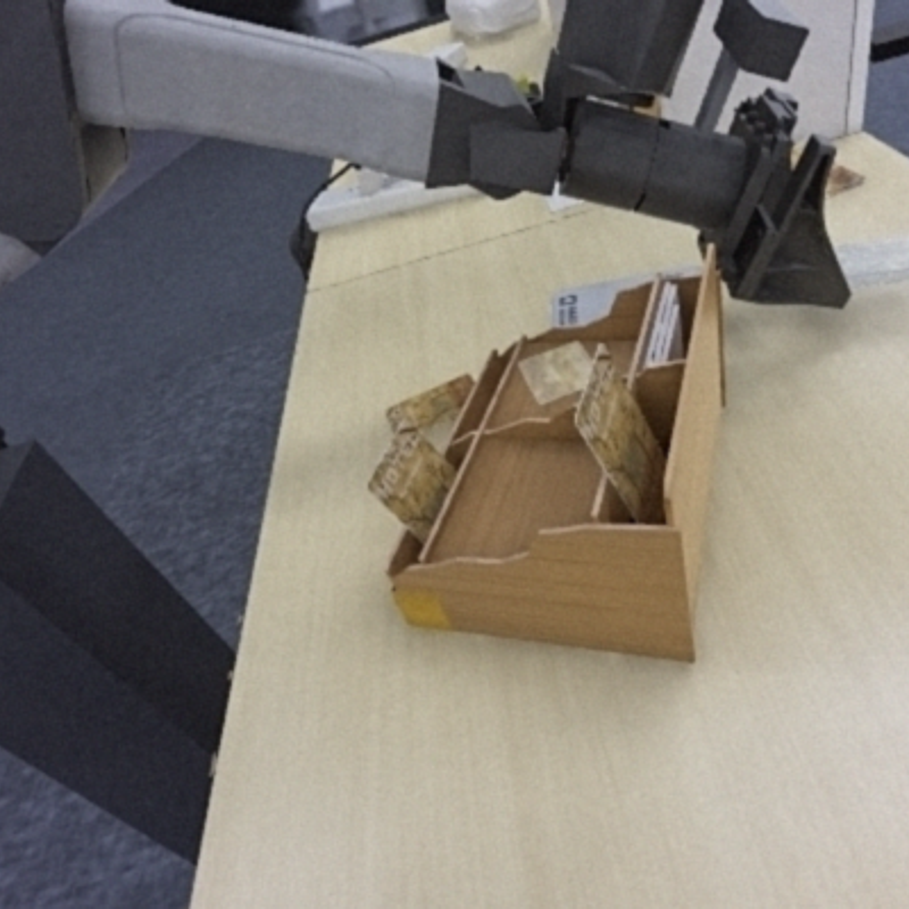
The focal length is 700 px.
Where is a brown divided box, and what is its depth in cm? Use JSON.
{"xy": [619, 589], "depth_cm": 30.9}
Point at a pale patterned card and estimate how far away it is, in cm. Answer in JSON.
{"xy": [564, 378], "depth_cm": 42.7}
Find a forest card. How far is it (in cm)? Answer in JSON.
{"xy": [610, 435], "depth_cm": 30.0}
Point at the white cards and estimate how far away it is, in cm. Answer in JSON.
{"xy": [666, 342], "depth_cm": 36.9}
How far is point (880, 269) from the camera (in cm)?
47.0
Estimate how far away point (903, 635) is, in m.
0.323
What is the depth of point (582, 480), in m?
0.363
